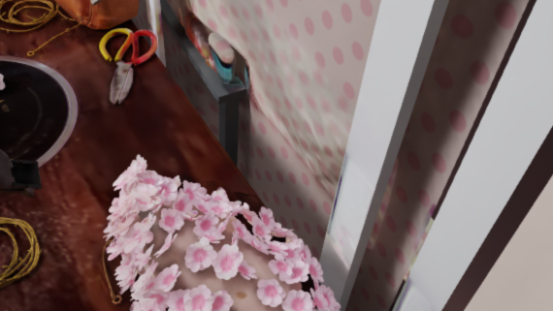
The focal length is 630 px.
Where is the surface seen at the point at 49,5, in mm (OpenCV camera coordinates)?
(-454, -301, 1267)

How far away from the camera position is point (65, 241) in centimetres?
93.5

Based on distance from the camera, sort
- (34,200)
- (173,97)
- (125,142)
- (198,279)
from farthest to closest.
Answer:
1. (173,97)
2. (125,142)
3. (34,200)
4. (198,279)

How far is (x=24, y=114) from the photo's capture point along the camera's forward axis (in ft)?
3.577

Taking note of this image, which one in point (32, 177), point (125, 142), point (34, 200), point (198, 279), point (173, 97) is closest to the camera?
point (32, 177)

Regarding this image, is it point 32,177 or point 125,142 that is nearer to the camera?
point 32,177

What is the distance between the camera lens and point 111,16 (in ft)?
4.007

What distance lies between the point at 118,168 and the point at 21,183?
0.292m

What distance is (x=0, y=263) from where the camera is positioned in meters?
0.905

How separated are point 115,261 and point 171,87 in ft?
1.213

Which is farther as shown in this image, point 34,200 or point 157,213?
point 34,200

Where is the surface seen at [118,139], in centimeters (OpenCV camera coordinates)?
(-26.8, -2.8, 107.0)

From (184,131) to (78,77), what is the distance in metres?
0.238

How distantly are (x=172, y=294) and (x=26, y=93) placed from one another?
0.525 metres

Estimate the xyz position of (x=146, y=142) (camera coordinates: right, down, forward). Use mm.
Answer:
(-221, -21, 1069)

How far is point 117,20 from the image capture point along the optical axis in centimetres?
123.9

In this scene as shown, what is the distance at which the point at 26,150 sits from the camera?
3.411ft

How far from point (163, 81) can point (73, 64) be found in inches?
6.87

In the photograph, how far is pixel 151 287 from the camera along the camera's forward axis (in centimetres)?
83.9

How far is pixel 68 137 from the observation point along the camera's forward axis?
1.064m

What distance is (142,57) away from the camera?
1.188 m

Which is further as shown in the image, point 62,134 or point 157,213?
point 62,134

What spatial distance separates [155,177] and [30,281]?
0.750ft
